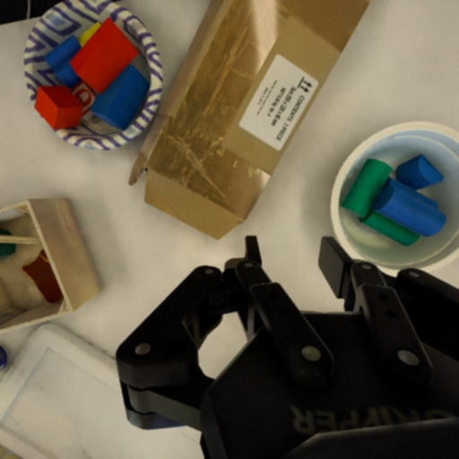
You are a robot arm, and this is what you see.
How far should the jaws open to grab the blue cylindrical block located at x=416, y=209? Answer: approx. 29 millimeters
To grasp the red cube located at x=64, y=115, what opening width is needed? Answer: approx. 48 millimeters
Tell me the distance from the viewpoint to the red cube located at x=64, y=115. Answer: approx. 271 millimeters
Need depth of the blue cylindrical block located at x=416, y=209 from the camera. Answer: approx. 257 millimeters
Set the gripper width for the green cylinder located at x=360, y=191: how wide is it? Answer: approx. 28 millimeters
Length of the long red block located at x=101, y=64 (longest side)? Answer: approx. 60 millimeters
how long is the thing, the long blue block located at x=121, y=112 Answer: approx. 65 millimeters
